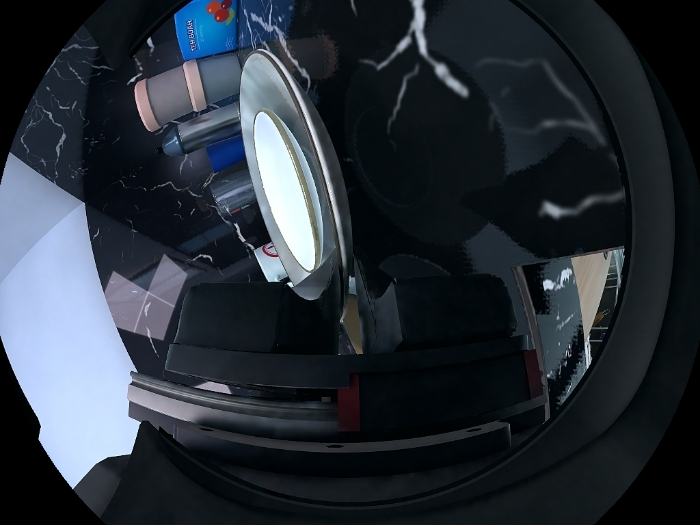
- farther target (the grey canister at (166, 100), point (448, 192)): the grey canister at (166, 100)
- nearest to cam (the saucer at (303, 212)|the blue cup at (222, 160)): the saucer
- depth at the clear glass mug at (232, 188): 43.2 centimeters
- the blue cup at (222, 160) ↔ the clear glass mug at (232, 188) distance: 13.1 centimeters
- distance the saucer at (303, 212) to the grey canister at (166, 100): 43.9 centimeters
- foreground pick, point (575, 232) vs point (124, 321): point (575, 232)
